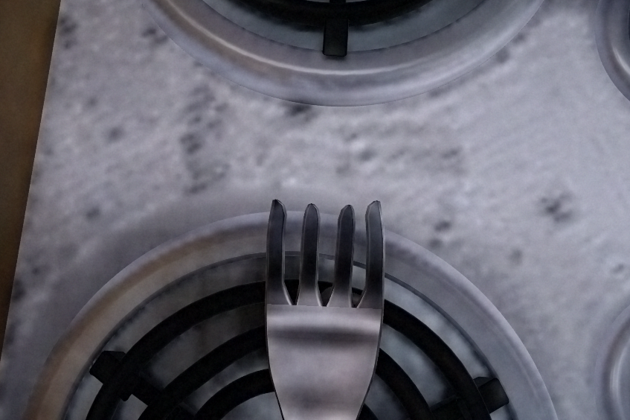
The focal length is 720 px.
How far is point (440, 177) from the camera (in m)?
0.195
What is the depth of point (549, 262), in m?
0.189
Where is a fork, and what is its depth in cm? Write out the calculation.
Position in the image: (325, 348)
Opposite edges: (264, 309), (383, 310)
Span in pixels = √((383 − 264)² + (310 − 309)²) = 119 px
Real span ≈ 2.3 cm
Distance = focal length × real span ÷ span in pixels = 720 × 2.3 ÷ 119 = 13.9 cm
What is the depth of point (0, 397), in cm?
18.5
